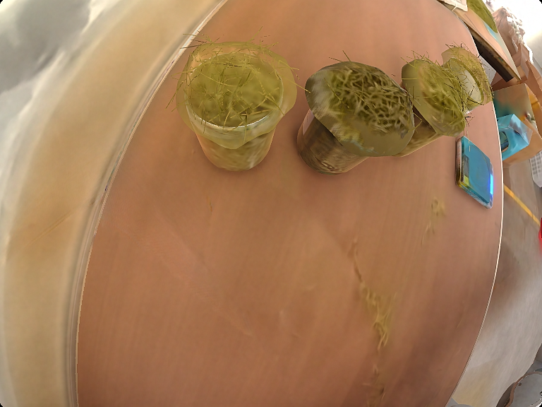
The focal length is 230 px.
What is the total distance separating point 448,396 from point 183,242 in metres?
0.588

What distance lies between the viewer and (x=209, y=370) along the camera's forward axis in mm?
233

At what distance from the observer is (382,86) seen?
0.157 m

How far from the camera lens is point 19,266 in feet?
0.462

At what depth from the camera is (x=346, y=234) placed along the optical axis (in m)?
0.278

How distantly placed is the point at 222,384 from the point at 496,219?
1.903 ft

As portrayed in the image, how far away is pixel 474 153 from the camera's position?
31.3cm

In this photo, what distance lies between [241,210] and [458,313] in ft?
1.346

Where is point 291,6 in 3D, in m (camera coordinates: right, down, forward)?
(0.039, -0.380, 0.335)

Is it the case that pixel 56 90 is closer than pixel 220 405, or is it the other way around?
pixel 56 90

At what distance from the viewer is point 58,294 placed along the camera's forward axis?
21.3 centimetres

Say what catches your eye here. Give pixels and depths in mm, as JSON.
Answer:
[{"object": "blue box", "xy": [505, 126], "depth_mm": 704}, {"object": "blue digital scale", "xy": [471, 174], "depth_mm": 303}]

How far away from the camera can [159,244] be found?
25.1 centimetres

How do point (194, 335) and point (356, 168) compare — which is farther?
point (356, 168)

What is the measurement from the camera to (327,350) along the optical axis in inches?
9.97

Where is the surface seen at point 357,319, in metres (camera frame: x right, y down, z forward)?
(0.113, 0.151, 0.264)

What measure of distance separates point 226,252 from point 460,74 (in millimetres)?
379

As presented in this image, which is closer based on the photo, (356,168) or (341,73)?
(341,73)
